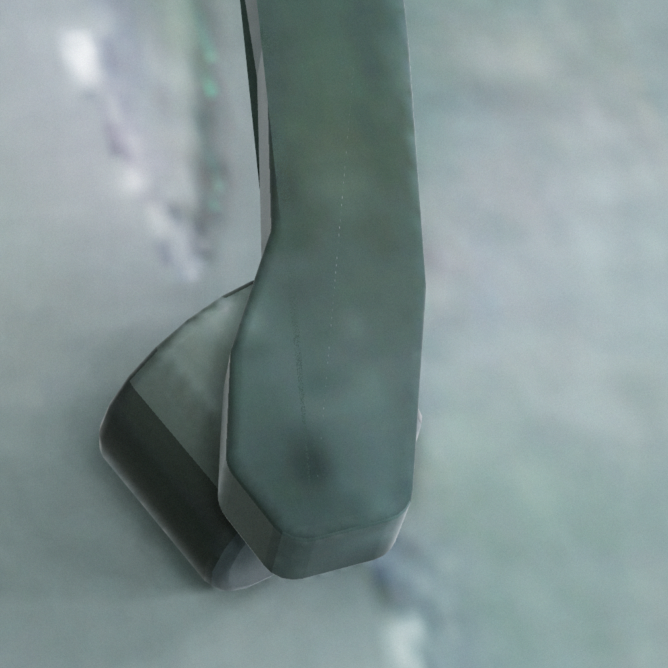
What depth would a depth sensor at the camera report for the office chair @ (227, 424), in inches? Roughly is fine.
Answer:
The office chair @ (227, 424) lies at roughly 19 in from the camera.
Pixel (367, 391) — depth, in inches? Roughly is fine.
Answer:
Pixel (367, 391) sits 19 in from the camera.
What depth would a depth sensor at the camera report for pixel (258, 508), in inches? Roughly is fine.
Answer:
The distance between the lens and pixel (258, 508) is 19 in.
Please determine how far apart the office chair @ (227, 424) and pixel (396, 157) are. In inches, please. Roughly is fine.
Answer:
Between the office chair @ (227, 424) and pixel (396, 157), the distance is 3 in.
